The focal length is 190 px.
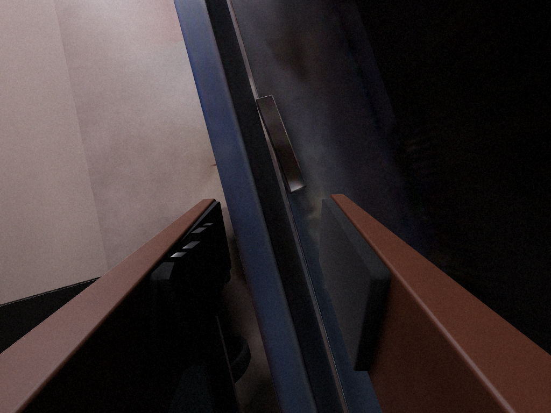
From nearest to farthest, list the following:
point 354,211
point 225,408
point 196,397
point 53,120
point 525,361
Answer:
point 525,361 → point 354,211 → point 196,397 → point 225,408 → point 53,120

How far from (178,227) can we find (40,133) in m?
1.241

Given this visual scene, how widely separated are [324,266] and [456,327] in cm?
4.1

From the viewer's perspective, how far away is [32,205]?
757mm

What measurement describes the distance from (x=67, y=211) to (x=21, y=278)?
31.1 centimetres

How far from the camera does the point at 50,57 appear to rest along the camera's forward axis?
80.2 cm

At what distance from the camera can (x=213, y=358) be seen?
0.406 m

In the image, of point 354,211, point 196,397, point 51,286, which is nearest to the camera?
point 354,211

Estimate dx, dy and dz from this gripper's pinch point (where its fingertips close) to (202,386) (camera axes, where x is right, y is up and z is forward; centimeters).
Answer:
(-12.4, -29.5, 25.0)

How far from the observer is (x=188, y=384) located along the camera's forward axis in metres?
0.318

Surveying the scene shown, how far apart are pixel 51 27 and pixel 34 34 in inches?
3.18

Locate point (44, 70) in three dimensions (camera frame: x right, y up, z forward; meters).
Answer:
(-0.982, 0.577, 0.798)

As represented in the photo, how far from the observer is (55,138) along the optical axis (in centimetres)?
77.4

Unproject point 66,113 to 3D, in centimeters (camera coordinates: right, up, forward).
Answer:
(-86.9, 38.8, 78.1)

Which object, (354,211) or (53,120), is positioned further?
(53,120)

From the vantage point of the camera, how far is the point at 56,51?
0.803 metres

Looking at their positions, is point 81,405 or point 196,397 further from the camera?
point 196,397

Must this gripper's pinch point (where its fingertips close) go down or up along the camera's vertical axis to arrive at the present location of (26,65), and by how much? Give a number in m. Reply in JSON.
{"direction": "up", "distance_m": 0.611}

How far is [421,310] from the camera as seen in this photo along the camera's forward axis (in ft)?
0.075

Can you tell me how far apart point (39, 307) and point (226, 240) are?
0.515 metres

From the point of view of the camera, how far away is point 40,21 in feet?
2.676

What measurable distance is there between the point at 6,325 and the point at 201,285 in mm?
583

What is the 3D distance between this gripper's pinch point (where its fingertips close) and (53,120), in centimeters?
122.3

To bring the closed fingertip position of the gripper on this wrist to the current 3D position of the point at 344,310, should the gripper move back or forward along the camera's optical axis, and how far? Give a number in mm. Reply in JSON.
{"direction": "back", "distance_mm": 24}

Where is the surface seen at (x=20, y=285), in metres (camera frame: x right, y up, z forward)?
(-0.997, -0.308, 0.735)

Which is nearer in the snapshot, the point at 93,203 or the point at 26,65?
the point at 93,203

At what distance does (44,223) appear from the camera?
2.459ft
